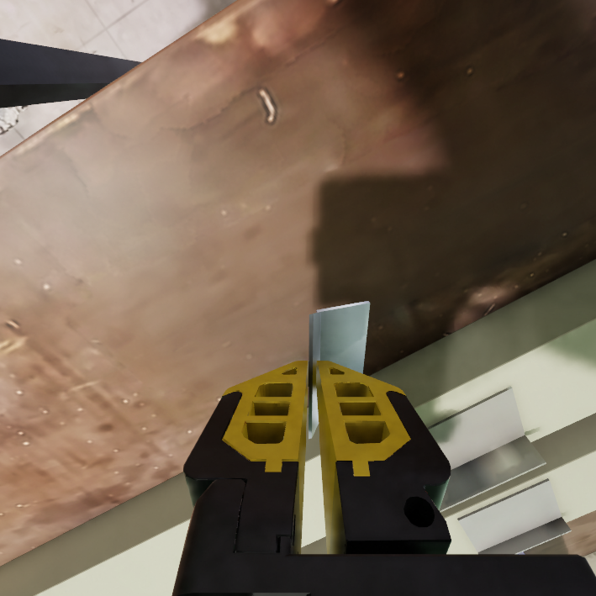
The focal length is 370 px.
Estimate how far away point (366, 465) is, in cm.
8.3
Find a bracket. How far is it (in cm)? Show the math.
Position in the image: (539, 505)
Edge pixels: (471, 542), (558, 505)
Span in the image = sqrt((558 - 471)**2 + (542 - 505)**2) = 95 px
True span ~ 6.8 cm
Distance = focal length * true span / span in the image = 370 * 6.8 / 95 = 26.5 cm
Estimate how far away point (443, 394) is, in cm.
20.5
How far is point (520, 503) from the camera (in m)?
0.262
